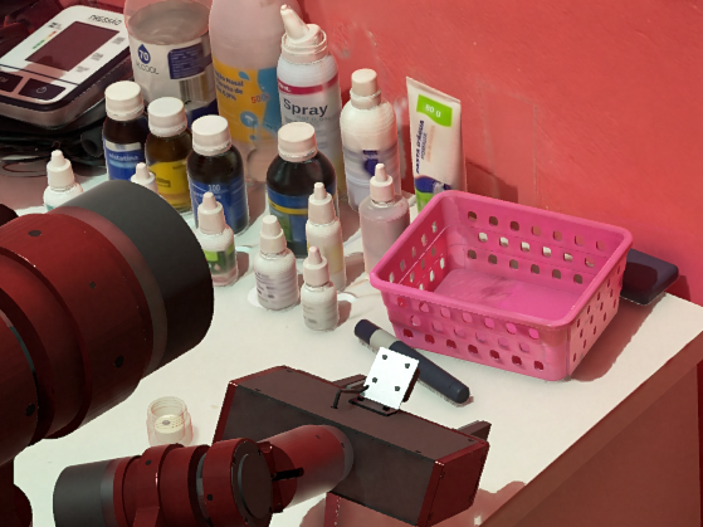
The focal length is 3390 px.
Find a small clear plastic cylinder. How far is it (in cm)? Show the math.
Pixel: (167, 414)
Edges: (146, 421), (191, 421)
Apparent size = 191 - 146 = 45 px
Real size: about 3.0 cm
Distance = focal length * real size / apparent size = 3390 * 3.0 / 45 = 226.0 cm
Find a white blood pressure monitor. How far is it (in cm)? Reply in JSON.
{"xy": [79, 62], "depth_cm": 261.8}
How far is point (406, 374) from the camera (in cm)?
214.1
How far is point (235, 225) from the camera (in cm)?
250.6
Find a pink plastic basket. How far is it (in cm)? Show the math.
Pixel: (491, 321)
Edges: (383, 255), (617, 311)
Apparent size = sqrt((617 - 383)^2 + (311 - 255)^2) = 241 px
Real size: about 16.9 cm
Distance = focal length * real size / apparent size = 3390 * 16.9 / 241 = 237.7 cm
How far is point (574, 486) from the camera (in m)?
2.350
